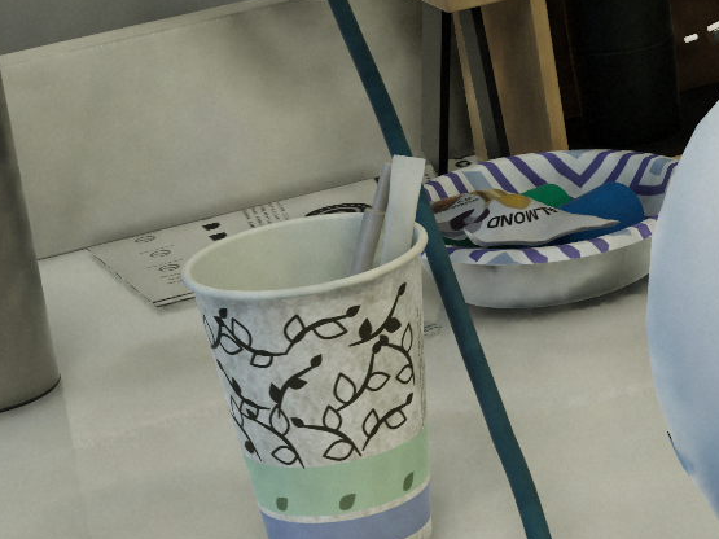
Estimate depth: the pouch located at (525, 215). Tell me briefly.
Somewhere near 143 cm.
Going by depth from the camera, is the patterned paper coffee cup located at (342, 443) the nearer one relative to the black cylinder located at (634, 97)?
Yes
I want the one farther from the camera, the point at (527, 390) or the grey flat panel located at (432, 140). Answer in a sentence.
It's the grey flat panel located at (432, 140).
